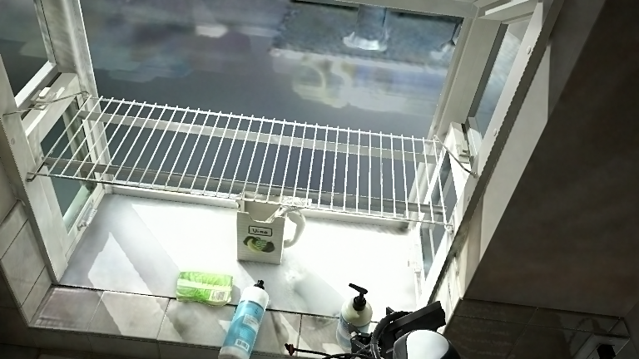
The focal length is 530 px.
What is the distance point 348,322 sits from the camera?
112.3 cm

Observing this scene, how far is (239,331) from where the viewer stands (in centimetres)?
112.8

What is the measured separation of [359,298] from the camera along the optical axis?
43.53 inches

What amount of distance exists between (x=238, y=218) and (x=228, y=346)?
28.6 centimetres

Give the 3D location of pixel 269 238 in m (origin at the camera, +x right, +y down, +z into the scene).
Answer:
(-0.118, 0.140, 1.274)

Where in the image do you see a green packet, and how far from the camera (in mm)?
(200, 284), 1252 mm

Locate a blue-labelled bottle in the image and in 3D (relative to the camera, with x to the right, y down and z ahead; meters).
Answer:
[256,298], at (-0.141, 0.267, 1.191)

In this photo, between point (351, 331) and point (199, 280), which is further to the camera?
point (199, 280)

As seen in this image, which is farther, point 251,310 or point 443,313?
point 251,310

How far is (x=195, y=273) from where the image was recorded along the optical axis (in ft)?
4.19

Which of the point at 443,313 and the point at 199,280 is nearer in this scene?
the point at 443,313

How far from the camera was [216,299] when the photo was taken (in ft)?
4.02

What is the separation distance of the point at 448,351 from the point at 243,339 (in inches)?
19.48

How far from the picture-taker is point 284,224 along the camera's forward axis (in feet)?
4.07

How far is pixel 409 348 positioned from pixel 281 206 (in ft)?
1.67

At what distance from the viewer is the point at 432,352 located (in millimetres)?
767

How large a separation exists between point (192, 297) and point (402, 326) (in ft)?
1.76

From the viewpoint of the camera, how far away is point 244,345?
3.644ft

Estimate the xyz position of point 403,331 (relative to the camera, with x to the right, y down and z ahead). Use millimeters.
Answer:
(144, 261, 909)
